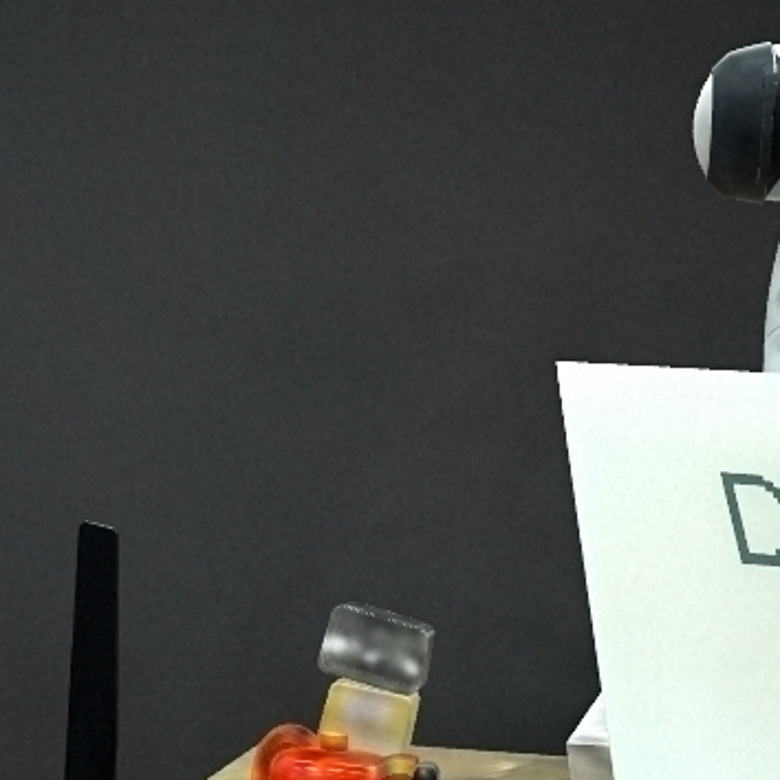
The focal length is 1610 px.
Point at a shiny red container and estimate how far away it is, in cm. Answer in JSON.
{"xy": [287, 763], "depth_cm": 158.6}
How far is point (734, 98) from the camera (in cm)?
104.0
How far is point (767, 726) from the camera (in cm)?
48.8
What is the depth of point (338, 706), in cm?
169.8
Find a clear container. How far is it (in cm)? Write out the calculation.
Position in the image: (358, 644)
Opposite edges: (319, 666), (418, 691)
Size in pixels = √((418 - 319)² + (691 - 666)²) = 102 px
Physical size ≈ 10.7 cm
Depth = focal length · physical size / size in pixels = 1610 · 10.7 / 102 = 168.9 cm
